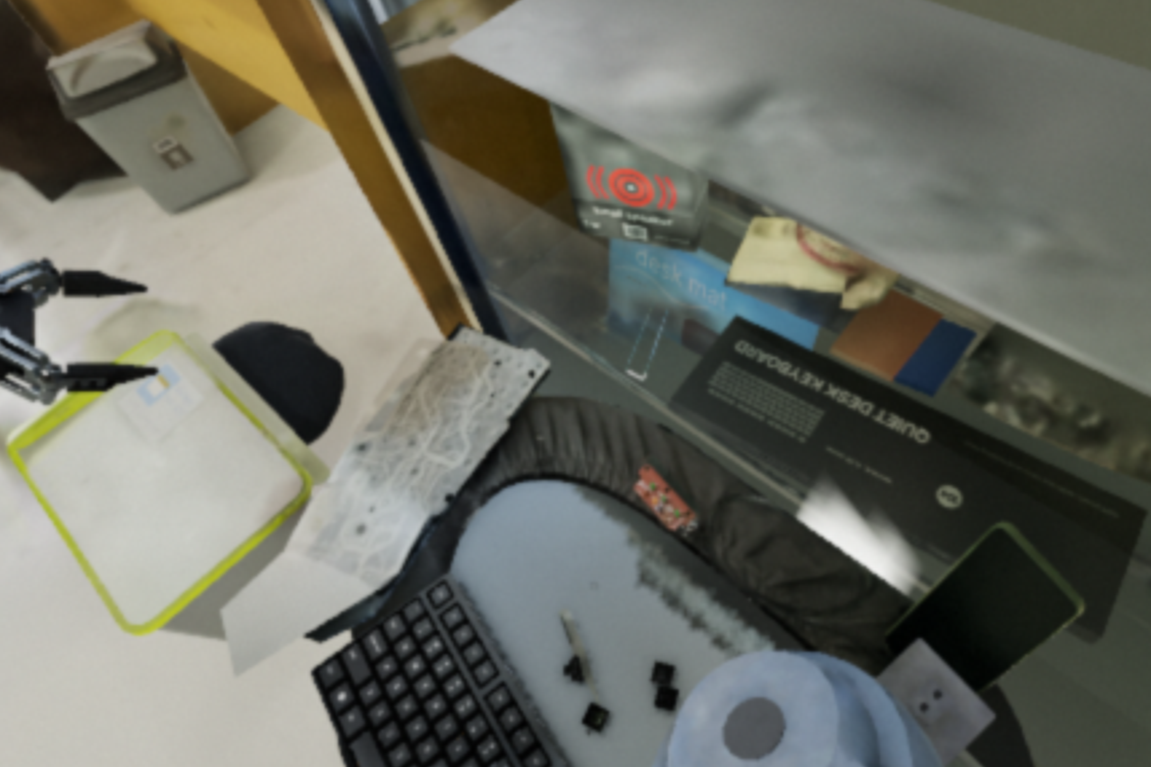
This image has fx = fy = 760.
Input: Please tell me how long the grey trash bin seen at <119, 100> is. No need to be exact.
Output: 38 cm
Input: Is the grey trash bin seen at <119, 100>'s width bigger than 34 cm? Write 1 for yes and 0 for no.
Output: 0
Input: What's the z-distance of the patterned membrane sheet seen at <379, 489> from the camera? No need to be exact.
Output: 72 cm
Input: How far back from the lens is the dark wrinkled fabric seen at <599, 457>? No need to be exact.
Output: 73 cm
